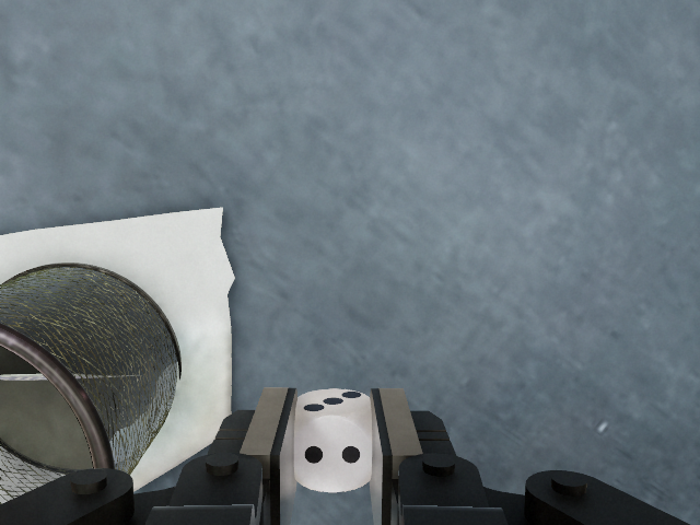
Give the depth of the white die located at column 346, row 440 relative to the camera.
The white die located at column 346, row 440 sits about 14.7 cm away.
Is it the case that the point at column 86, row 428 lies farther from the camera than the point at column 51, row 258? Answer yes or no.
no
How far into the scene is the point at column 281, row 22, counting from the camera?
I'd estimate 26.5 cm.
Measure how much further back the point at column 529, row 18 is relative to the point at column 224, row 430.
It's 12.7 cm deeper.
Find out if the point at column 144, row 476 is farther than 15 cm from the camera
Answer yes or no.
yes
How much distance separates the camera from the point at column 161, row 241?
Its depth is about 27.4 cm.
